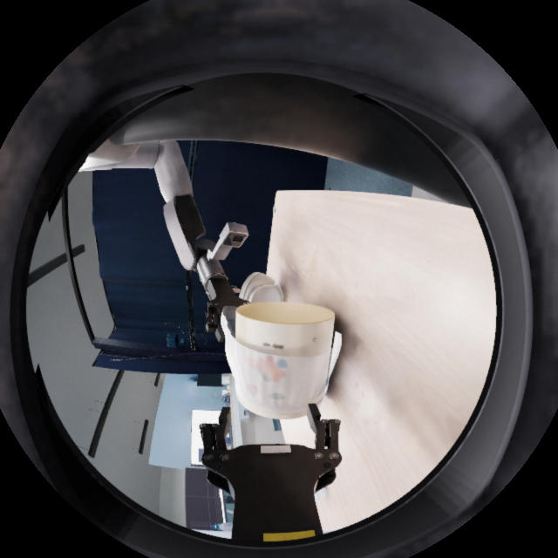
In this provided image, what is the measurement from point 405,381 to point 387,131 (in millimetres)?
240

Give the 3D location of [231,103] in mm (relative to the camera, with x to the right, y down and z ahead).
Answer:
(-41, -153, 137)

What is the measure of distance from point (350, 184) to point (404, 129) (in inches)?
49.07

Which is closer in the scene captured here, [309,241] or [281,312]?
[281,312]

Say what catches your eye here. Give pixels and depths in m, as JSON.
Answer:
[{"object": "tabletop bin", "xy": [292, 372], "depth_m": 0.207}]

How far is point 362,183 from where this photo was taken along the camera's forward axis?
113.3 cm

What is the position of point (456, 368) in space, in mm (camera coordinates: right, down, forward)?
(117, 59, 96)

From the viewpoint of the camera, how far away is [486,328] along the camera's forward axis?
0.262ft

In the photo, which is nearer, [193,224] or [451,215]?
[451,215]

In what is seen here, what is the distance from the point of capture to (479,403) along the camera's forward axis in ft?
0.03

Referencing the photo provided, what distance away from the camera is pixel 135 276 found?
156.0 centimetres

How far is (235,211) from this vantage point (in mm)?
1544

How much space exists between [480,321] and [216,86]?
25.8 centimetres

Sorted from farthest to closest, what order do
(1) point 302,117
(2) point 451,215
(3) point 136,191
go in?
(3) point 136,191 → (1) point 302,117 → (2) point 451,215

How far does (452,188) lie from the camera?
0.22 meters

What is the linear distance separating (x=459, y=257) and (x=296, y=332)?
16.6cm

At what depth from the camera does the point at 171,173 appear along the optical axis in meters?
0.45

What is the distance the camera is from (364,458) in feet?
0.54
